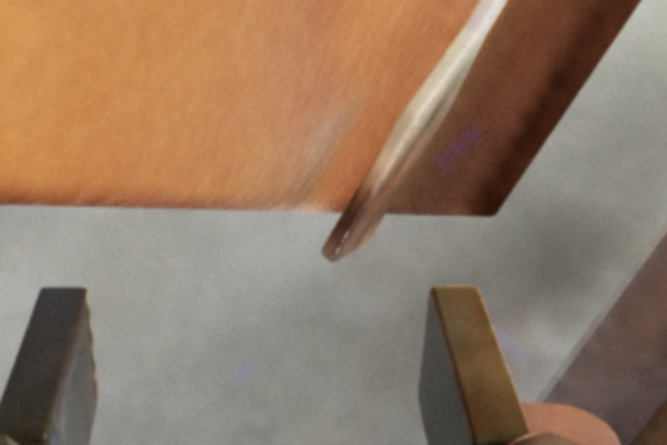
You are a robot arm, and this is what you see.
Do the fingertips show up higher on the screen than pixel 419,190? No.
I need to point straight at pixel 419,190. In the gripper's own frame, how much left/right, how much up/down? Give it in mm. 38 mm to the right, 10 mm down.
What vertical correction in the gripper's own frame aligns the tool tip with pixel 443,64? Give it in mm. 37 mm up.
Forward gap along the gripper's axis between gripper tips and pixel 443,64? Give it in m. 0.022 m.
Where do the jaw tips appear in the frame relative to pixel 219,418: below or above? Above.
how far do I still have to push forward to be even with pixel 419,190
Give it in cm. 7.5 cm.
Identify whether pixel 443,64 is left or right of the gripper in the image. Right.
